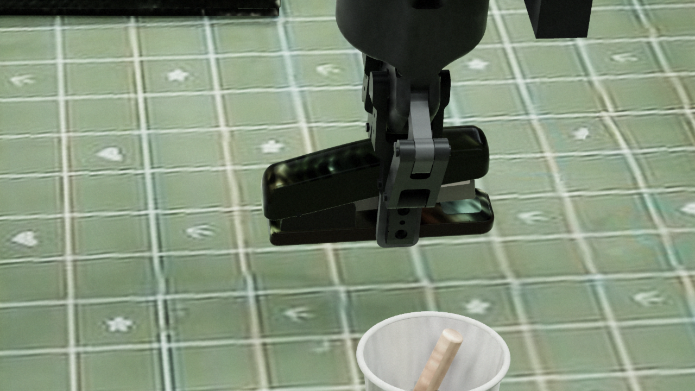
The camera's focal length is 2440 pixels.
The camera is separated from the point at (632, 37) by 5 feet.
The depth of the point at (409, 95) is 4 feet.
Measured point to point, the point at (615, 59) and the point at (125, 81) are 1 foot apart.
